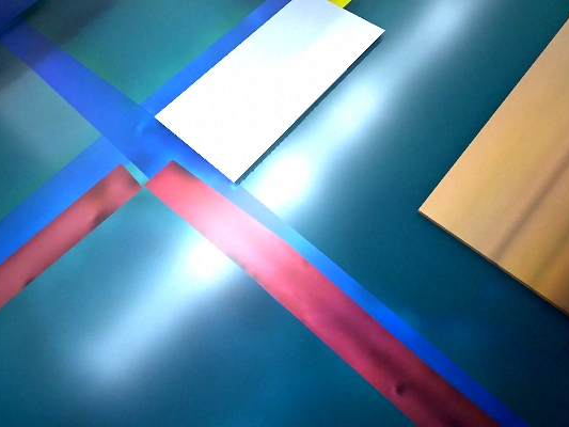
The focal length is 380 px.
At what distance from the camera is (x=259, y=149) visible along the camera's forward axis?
0.154m

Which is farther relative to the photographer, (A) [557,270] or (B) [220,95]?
(B) [220,95]

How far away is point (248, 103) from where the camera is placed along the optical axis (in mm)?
163

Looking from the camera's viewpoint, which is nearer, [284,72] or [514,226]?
[514,226]

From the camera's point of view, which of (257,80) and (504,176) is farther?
(257,80)

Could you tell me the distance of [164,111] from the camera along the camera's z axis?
16.4cm

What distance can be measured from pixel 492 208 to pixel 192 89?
0.131 metres

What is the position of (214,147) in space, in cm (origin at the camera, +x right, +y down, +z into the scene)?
(-3.0, -2.7, 15.5)

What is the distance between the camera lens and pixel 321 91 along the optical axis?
0.163 meters

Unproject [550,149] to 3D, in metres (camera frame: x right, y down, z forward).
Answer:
(0.098, -0.024, 0.146)

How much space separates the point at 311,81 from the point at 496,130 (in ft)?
0.250

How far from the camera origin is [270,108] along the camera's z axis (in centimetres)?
16.1

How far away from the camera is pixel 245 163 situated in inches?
5.97

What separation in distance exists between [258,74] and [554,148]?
0.120m

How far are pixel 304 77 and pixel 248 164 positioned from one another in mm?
49

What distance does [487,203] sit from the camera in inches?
5.51

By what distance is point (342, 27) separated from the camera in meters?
0.177

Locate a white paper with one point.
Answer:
(217, 114)
